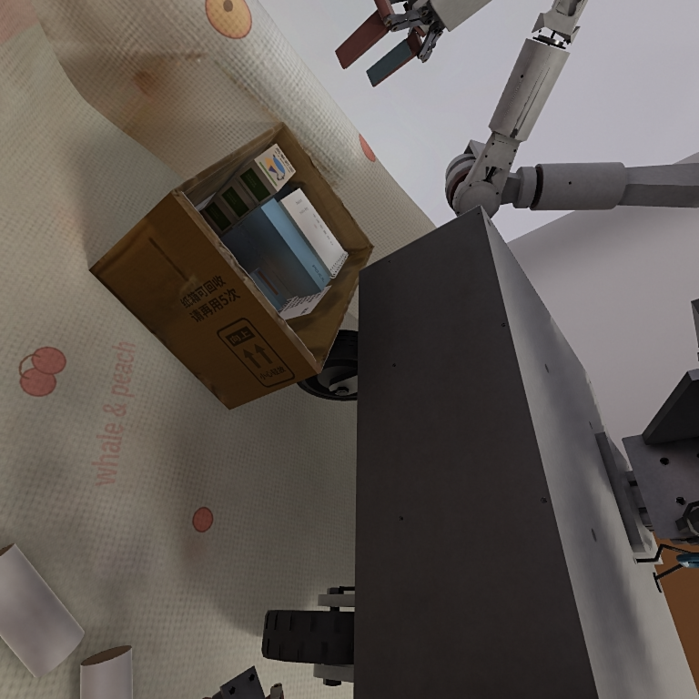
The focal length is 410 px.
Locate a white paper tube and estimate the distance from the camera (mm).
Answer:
(33,611), 331 mm

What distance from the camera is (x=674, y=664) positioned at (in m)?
0.511

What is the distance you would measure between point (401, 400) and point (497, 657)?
0.234 m

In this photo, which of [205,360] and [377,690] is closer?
[377,690]

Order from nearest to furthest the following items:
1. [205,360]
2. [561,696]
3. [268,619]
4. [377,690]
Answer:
1. [561,696]
2. [377,690]
3. [268,619]
4. [205,360]

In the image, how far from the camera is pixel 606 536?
44.0cm

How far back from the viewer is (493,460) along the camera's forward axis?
356 millimetres

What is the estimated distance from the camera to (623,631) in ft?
1.171

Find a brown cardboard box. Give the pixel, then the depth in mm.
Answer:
(155, 285), 482 mm

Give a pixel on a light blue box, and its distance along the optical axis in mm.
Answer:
[297, 273], 618 mm

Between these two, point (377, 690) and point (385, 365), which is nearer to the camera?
point (377, 690)

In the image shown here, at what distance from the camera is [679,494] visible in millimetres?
545

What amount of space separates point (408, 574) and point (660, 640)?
1.239 ft

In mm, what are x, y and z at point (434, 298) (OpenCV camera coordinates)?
(102, -61, 487)

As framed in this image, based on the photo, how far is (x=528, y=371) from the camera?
40.5 centimetres

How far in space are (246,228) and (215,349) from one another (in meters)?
0.201

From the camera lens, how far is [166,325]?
0.521m

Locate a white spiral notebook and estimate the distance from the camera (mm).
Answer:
(318, 244), 647 mm

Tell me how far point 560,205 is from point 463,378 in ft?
1.193

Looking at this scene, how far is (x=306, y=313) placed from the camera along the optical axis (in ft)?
1.900

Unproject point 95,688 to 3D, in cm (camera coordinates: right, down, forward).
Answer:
(-22.0, 29.3, 35.1)
